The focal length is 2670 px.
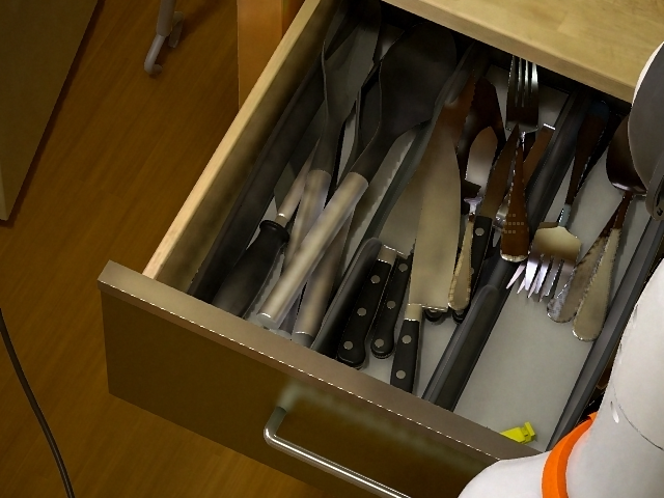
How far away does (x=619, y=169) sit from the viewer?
2302 millimetres

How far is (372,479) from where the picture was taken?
6.825 ft

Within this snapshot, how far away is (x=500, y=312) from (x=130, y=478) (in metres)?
0.82

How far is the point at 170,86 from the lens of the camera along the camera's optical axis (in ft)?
10.54

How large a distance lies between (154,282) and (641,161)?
669 mm

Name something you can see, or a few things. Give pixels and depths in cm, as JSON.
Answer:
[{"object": "spoon", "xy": [575, 288], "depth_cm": 224.8}, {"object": "kitchen knife", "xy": [387, 328], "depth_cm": 221.4}, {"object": "large knife", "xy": [435, 248], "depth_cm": 225.2}, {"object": "metal cutlery", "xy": [515, 247], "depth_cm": 224.8}, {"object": "black kitchen utensil", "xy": [340, 74], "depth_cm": 234.0}]

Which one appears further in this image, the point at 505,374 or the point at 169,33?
the point at 169,33

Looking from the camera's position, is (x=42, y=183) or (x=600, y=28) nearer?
(x=600, y=28)

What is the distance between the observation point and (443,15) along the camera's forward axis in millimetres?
2178

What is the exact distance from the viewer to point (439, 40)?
2366 millimetres

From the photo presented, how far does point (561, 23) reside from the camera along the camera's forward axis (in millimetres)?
2169

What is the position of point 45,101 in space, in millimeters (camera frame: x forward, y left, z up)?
(3095, 333, 171)

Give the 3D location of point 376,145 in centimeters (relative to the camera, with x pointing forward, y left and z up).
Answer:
(227.2, -3.8, 8.8)

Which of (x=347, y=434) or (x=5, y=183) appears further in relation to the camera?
(x=5, y=183)

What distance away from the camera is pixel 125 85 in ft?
10.54

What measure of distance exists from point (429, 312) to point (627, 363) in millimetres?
734

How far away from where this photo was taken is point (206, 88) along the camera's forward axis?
321.4cm

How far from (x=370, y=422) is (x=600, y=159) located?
1.298ft
